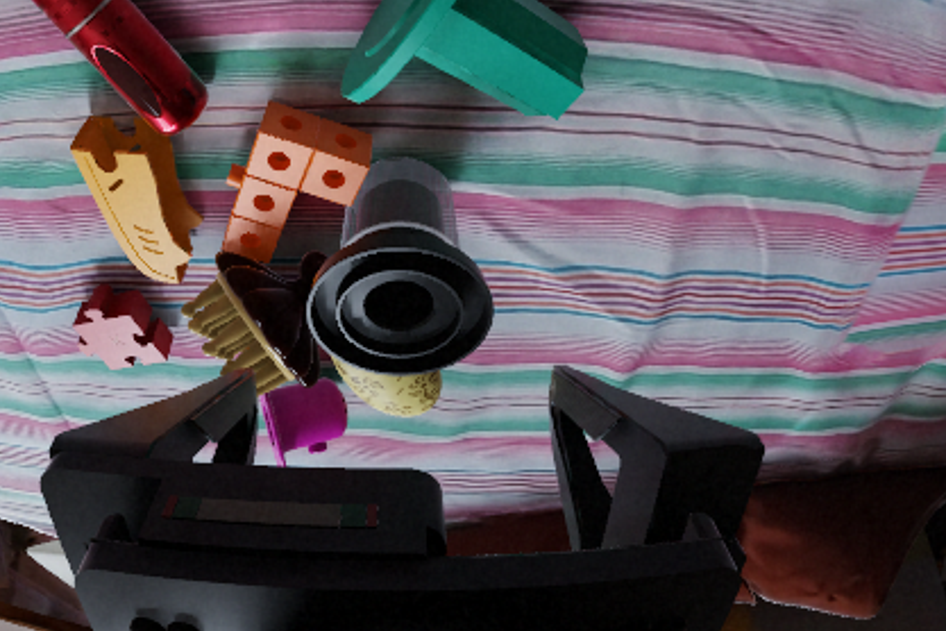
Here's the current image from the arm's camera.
The depth of the orange linking cubes is 25.5cm.
The direct distance between the black gray container located at (404, 239) and the orange linking cubes located at (259, 203) works out to 7.3cm.
The z-distance from the camera to the rust brown cloth is 41.1cm.
A gripper closing on the black gray container needs an opening of about 5.6cm.
